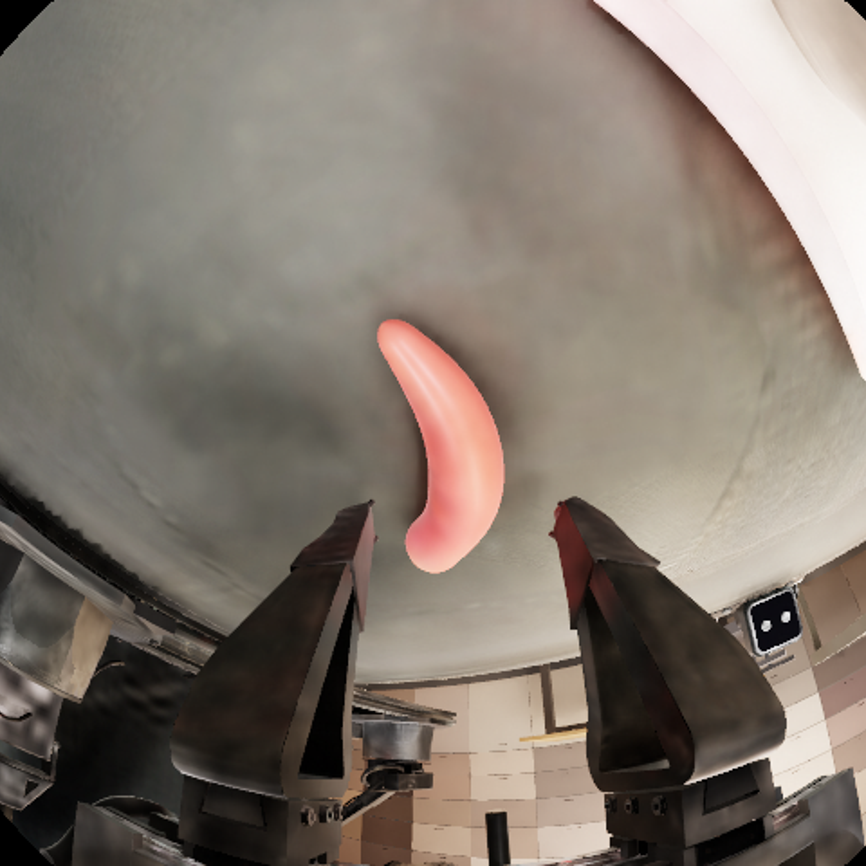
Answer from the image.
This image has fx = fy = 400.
1. Say whether the arm needs to shift left or right to align with the point at (53, 260).
left
2. Which one is closer to the fingertips here, the point at (433, 188) or the point at (125, 365)?
point at (433, 188)
3. How far must the end effector move forward until its tips are level with the point at (53, 260)? Measure in millimeters. Number only.
16
